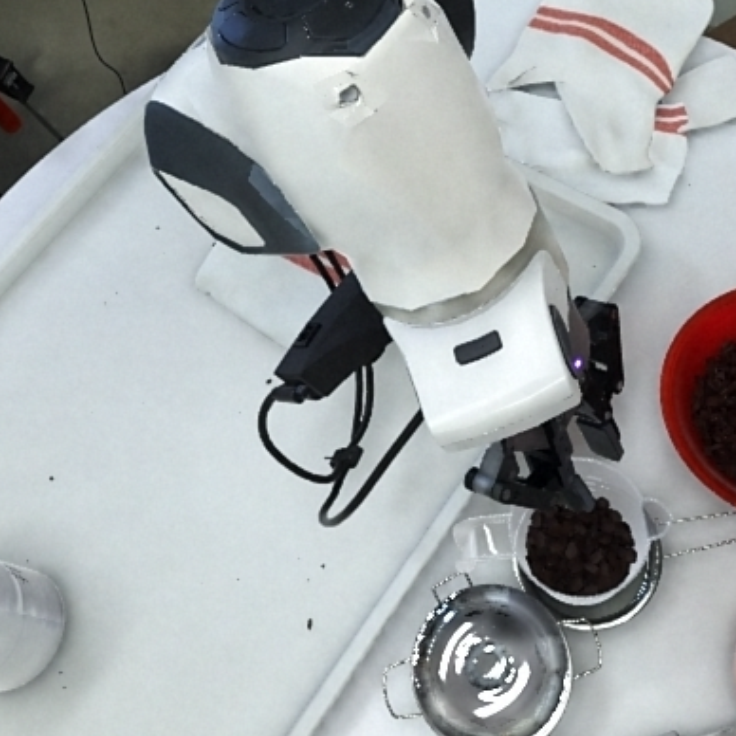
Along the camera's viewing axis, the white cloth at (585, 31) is 0.735 m out.
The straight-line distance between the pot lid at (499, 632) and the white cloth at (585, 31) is 0.498 m.
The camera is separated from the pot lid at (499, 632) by 0.542 m.
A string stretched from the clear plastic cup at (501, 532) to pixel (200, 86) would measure 0.316 m.
